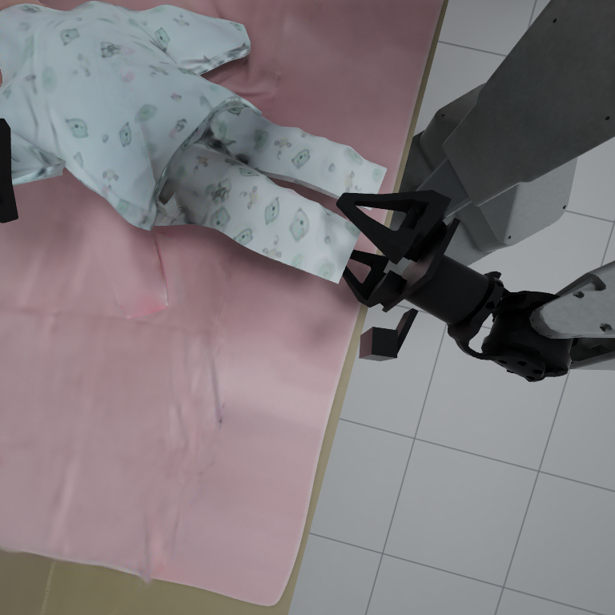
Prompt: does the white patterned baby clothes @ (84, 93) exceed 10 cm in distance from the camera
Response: Yes.

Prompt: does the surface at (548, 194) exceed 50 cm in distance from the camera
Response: Yes.

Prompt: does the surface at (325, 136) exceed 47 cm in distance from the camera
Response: No.

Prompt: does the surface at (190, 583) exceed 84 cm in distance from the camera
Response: No.

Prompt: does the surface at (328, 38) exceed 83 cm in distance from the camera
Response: No.

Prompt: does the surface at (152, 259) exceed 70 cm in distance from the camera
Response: No.

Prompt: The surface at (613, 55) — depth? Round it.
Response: 26 cm or so.

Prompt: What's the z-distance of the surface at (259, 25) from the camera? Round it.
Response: Looks like 34 cm.

